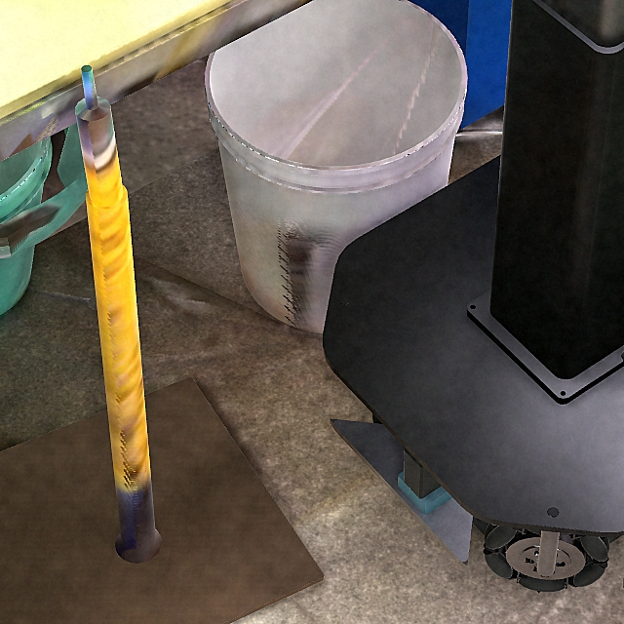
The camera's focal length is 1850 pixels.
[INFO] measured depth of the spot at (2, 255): 2.3 metres
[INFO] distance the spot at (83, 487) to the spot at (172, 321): 0.3 metres
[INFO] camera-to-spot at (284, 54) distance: 2.5 metres
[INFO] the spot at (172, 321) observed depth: 2.5 metres
